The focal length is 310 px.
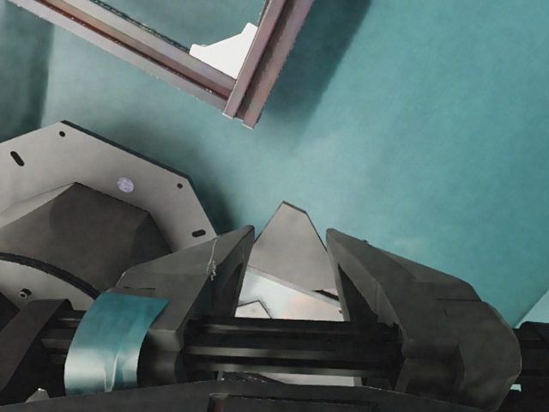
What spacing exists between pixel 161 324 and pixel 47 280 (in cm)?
12.2

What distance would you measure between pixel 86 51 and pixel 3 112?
0.274 ft

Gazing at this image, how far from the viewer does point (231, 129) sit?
0.769 ft

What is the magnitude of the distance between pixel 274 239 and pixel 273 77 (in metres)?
0.088

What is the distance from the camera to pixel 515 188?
0.814 ft

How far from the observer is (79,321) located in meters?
0.086

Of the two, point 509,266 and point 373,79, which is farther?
point 509,266

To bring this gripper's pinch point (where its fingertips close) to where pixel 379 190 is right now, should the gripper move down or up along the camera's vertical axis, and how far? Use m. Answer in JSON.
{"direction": "up", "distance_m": 0.026}

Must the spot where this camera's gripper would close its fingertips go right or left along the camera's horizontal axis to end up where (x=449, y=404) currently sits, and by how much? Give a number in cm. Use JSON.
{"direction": "right", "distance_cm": 2.4}

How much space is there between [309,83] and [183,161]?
0.113 meters

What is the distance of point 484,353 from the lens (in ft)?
0.232

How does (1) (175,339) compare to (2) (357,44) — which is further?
(2) (357,44)

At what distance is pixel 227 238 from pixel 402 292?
7.3 cm

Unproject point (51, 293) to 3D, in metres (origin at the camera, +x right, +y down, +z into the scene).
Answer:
(-0.116, 0.046, 0.163)

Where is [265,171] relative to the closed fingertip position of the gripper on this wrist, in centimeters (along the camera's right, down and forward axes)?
(-1.5, -4.1, 8.5)

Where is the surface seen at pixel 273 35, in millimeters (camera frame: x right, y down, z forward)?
(-1, -92, 170)

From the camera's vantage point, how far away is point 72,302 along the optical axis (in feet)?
0.544

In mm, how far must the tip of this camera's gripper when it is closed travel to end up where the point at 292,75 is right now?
114

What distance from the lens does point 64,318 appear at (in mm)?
87

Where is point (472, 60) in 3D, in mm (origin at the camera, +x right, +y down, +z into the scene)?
(129, -95, 206)

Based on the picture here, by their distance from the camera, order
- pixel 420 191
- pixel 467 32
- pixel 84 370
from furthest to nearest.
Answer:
1. pixel 420 191
2. pixel 467 32
3. pixel 84 370

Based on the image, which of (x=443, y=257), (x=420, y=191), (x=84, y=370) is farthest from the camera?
(x=443, y=257)

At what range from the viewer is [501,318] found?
0.254 ft

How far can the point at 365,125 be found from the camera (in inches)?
9.02

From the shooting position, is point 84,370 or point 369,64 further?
point 369,64

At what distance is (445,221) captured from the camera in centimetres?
26.5

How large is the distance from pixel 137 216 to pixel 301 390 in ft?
0.629
